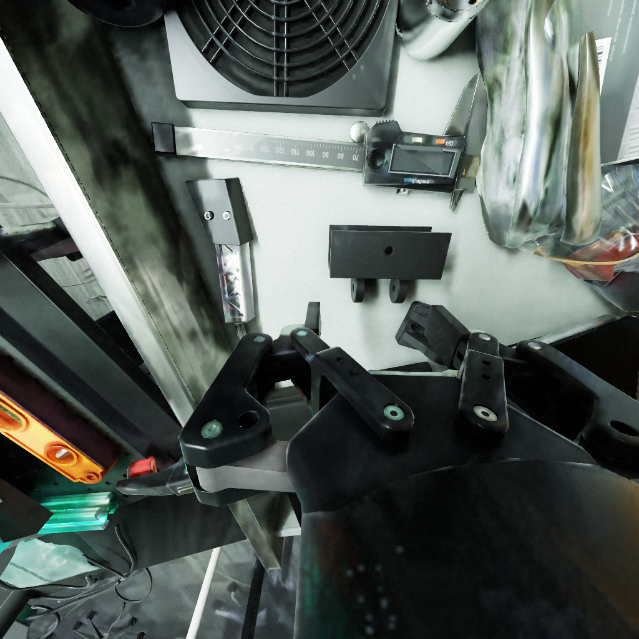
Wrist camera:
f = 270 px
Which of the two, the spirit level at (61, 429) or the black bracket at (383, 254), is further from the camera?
The spirit level.
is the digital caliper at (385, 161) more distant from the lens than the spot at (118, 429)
Nope.
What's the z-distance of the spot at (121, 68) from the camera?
16.0 cm.
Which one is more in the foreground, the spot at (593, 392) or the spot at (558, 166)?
The spot at (593, 392).
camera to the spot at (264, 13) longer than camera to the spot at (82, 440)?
Nope.
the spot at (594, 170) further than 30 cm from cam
Nope.
